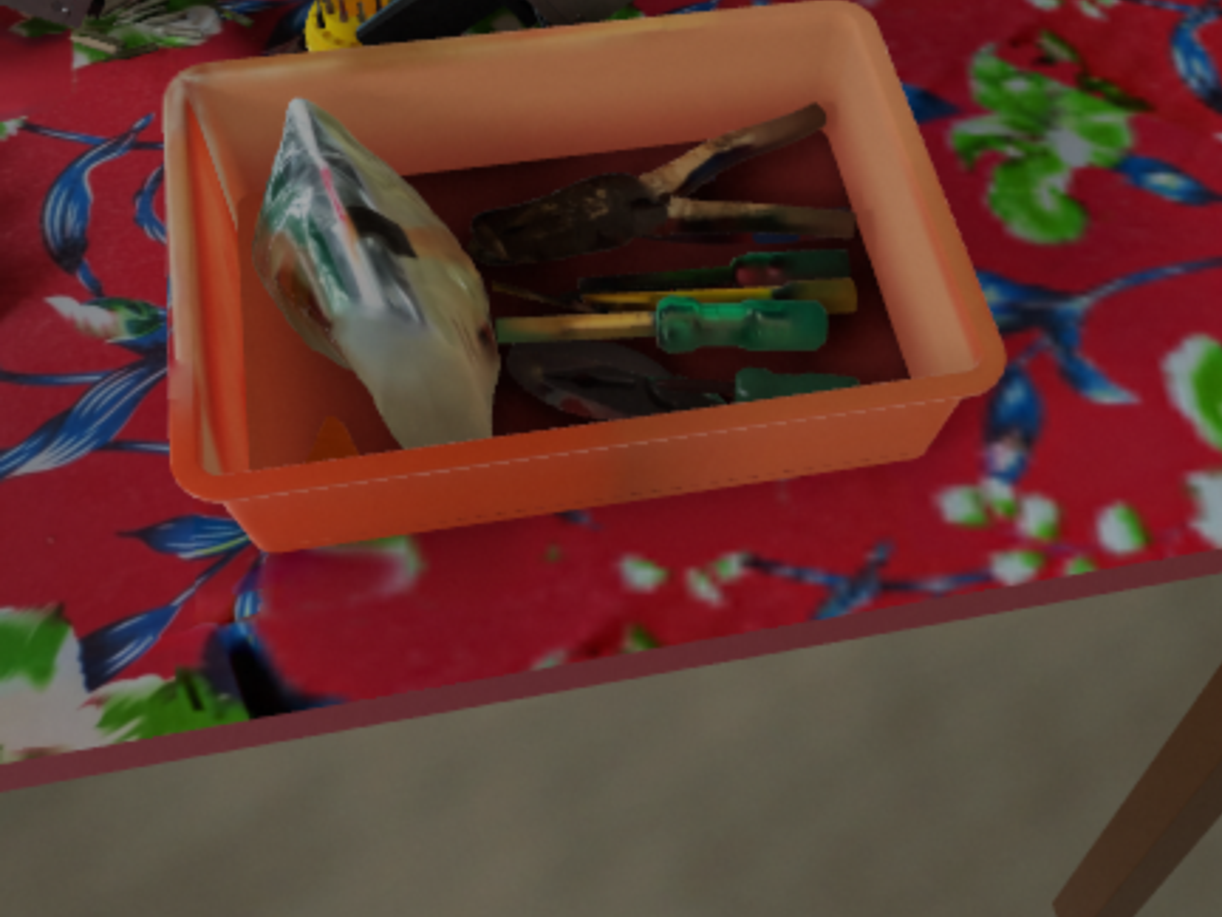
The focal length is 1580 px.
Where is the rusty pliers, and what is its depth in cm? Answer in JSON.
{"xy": [586, 205], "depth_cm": 65.0}
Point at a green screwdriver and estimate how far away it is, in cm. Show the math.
Pixel: (756, 267)
Edges: (577, 278), (851, 266)
Size in pixels = √((851 - 577)² + (278 - 266)²) = 274 px
Real size ≈ 11.2 cm
Distance = focal length · real size / size in pixels = 1580 · 11.2 / 274 = 64.6 cm
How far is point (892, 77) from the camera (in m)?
0.642
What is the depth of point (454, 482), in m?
0.554
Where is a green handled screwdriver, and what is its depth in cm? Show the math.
Pixel: (691, 329)
Edges: (495, 324), (828, 324)
Size in pixels = 828 - 495 = 333 px
Real size ≈ 13.0 cm
Distance = focal length · real size / size in pixels = 1580 · 13.0 / 333 = 61.7 cm
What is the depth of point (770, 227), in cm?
65.1
